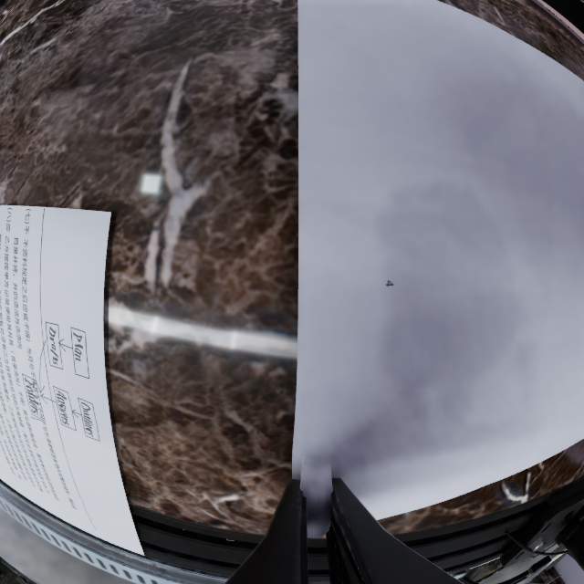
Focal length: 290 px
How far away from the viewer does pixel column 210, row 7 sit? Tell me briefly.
Approximately 62 millimetres.
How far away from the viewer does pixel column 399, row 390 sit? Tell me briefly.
Approximately 77 millimetres.
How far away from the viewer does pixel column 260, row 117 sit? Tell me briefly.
Approximately 71 millimetres.
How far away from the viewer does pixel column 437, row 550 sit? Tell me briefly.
Approximately 110 millimetres.
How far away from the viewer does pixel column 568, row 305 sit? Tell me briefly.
Approximately 80 millimetres.
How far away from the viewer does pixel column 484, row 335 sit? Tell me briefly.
Approximately 78 millimetres.
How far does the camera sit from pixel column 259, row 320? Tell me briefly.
About 81 millimetres.
